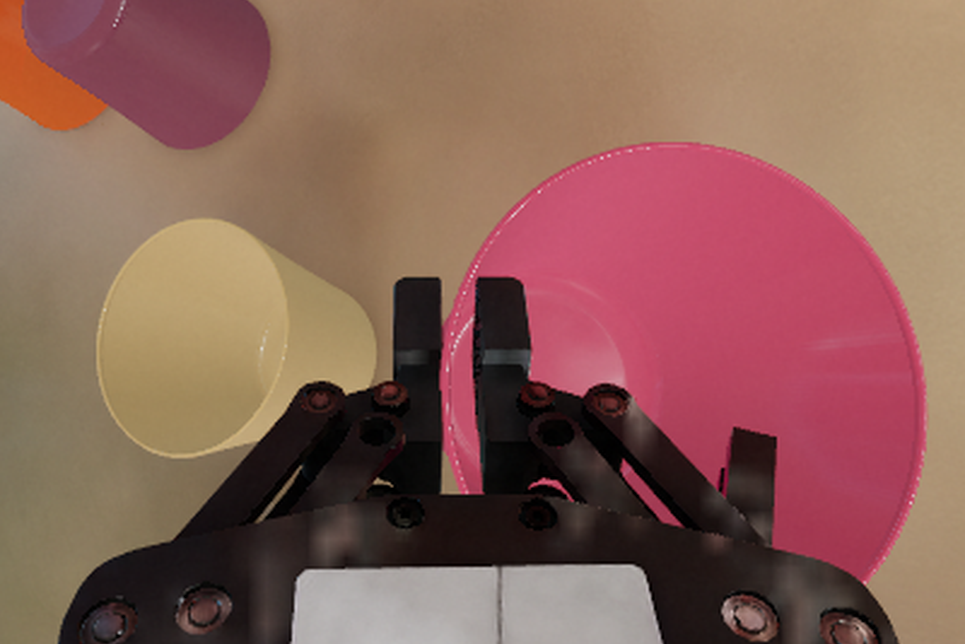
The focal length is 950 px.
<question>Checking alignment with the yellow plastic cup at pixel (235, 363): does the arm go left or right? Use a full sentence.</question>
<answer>To reach the yellow plastic cup at pixel (235, 363), the hand has to go left.</answer>
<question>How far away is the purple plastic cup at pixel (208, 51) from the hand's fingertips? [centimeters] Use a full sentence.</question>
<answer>From the end effector fingertips to the purple plastic cup at pixel (208, 51) it is 27.1cm.</answer>
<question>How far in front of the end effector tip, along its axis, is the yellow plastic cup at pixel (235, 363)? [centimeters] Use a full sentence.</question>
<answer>Counting only the direction the gripper points, the yellow plastic cup at pixel (235, 363) is ahead of the jaw tips by 15.7cm.</answer>
